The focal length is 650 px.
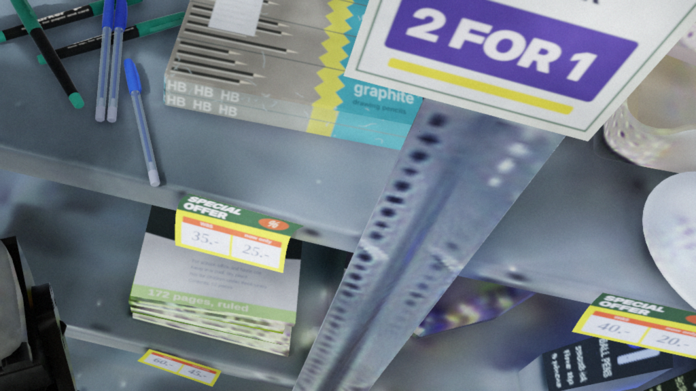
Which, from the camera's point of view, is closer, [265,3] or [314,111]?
[314,111]

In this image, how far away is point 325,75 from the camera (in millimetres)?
586

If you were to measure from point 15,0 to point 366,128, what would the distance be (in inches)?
13.11

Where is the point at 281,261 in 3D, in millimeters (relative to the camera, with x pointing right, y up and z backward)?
(-59, -58, -571)

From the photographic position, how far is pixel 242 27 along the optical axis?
0.599 metres

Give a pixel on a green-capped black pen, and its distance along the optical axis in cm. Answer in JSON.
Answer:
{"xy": [56, 66], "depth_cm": 54.9}

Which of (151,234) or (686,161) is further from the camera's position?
(151,234)

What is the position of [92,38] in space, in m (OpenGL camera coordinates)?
(-0.231, 0.142, -0.589)

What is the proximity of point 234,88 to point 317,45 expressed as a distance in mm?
98

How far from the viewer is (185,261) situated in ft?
2.808

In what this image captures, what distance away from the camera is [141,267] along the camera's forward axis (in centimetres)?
83.8

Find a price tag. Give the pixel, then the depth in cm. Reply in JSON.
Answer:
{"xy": [226, 227], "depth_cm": 55.2}

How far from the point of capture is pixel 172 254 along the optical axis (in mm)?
857

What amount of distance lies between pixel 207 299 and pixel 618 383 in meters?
0.572

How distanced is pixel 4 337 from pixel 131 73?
1.195 feet

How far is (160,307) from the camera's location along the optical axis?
0.828 meters

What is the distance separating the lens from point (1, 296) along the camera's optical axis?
0.256 m

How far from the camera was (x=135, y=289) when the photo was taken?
0.820m

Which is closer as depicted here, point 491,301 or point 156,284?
point 156,284
